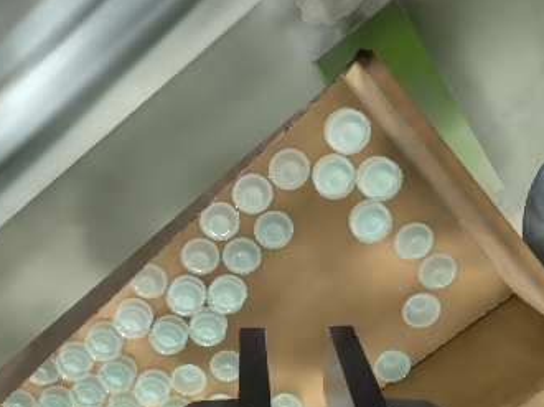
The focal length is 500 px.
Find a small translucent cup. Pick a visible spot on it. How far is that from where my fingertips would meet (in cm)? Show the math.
Where the fingertips would meet: pixel (294, 363), depth ≈ 13.6 cm
Small translucent cup: pixel (431, 272), depth ≈ 17.6 cm
Ahead = object depth - fingertip depth = 17.6 - 13.6 = 4.0 cm
Right of the fingertips ≈ 5.2 cm
Down from the fingertips ≈ -2.4 cm
Straight-line distance = sqrt(ahead^2 + right^2 + down^2) = sqrt(4.0^2 + 5.2^2 + (-2.4)^2) = 7.0 cm
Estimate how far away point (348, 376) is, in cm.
10.9
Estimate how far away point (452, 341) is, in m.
0.189
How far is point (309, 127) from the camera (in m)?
0.163
